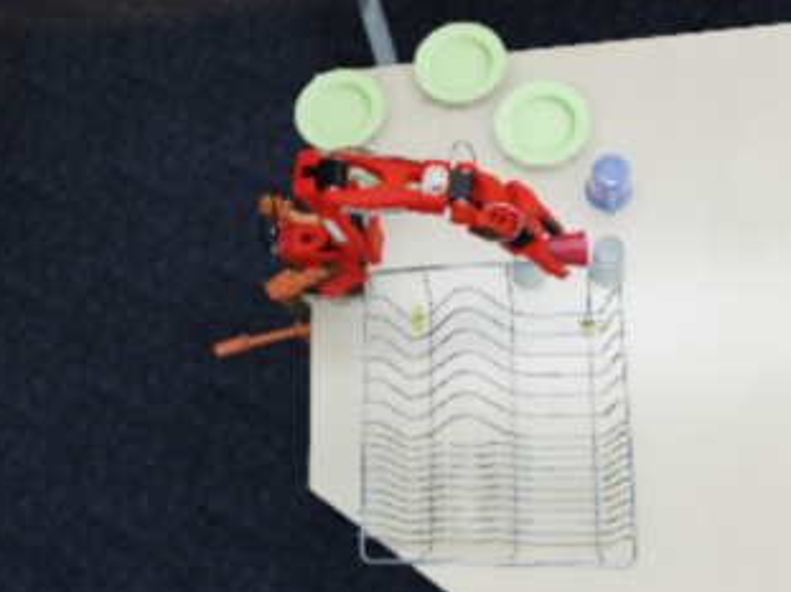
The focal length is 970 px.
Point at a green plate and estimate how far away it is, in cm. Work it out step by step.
Position in the image: (451, 77)
Edge pixels: (415, 62), (506, 62)
Span in pixels = 506 - 415 = 91 px
Physical span: about 12.5 cm
Distance from the camera = focal length * physical span / span in pixels = 970 * 12.5 / 91 = 133.2 cm
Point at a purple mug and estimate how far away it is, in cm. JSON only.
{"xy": [611, 196], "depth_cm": 120.1}
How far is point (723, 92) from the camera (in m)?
1.275
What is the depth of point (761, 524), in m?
1.103
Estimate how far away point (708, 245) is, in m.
1.215
